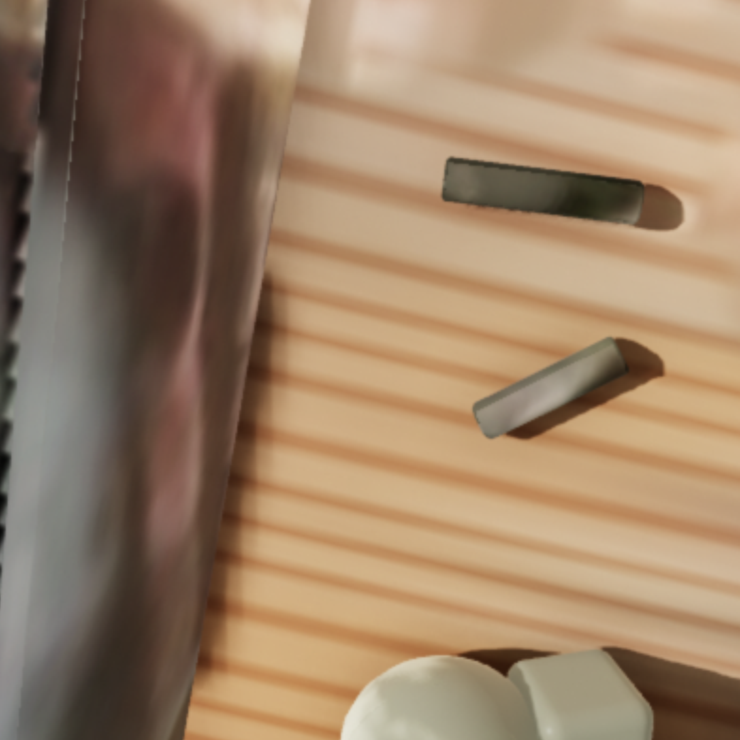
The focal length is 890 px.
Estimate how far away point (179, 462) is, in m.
0.07
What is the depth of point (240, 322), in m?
0.08
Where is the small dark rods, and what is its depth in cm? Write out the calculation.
Pixel: (520, 185)
Opposite edges: (444, 178), (641, 203)
Span in pixels = sqrt((641 - 444)**2 + (203 - 178)**2) = 199 px
True span ~ 1.7 cm
Depth = focal length * true span / span in pixels = 890 * 1.7 / 199 = 7.6 cm
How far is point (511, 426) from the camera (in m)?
0.09
